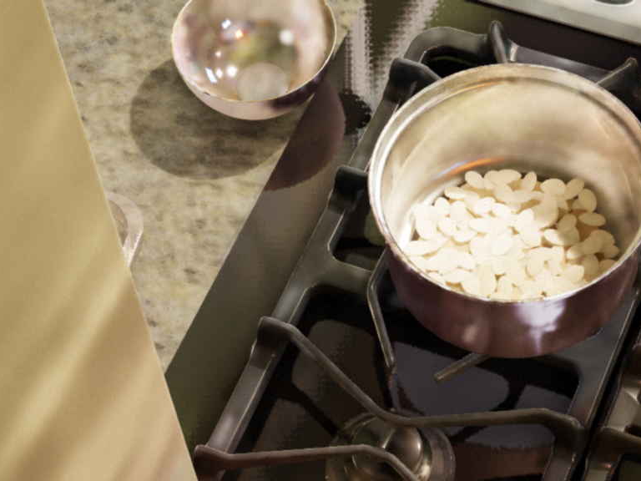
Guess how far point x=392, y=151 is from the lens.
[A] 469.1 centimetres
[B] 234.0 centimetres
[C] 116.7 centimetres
[C]
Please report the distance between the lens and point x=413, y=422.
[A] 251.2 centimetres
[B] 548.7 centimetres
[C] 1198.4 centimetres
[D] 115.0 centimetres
[D]
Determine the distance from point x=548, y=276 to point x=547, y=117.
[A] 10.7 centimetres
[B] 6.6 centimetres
[A]
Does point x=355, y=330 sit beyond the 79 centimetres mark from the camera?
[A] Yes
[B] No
[A]
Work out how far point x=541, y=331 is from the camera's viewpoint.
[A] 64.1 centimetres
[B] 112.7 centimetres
[B]
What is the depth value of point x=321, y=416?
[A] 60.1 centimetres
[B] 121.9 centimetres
[B]
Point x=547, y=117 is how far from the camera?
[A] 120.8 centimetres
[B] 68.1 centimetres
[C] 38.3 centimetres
[A]
